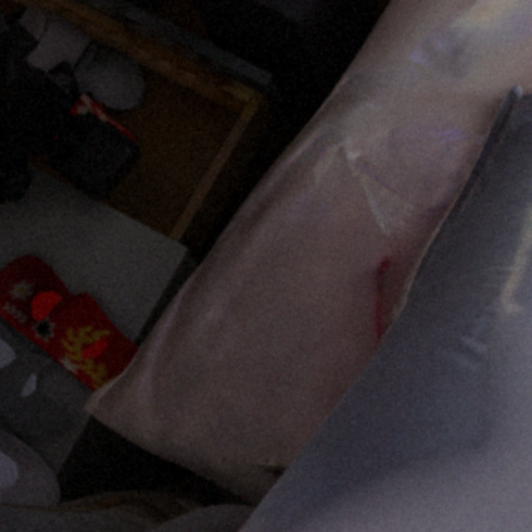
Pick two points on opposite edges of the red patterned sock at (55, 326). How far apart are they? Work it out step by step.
True size ≈ 6.1 cm
Opposite edges: (39, 347), (84, 292)
Size in pixels = √((84 - 39)² + (347 - 292)²) = 71 px
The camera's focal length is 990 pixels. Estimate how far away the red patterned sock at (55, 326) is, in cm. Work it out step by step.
Depth = focal length · true size / size in pixels = 990 · 6.1 / 71 = 85.1 cm
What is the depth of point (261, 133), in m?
1.044
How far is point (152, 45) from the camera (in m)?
1.004
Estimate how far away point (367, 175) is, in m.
0.768
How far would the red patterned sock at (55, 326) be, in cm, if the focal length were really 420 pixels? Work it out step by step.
Depth = focal length · true size / size in pixels = 420 · 6.1 / 71 = 36.1 cm
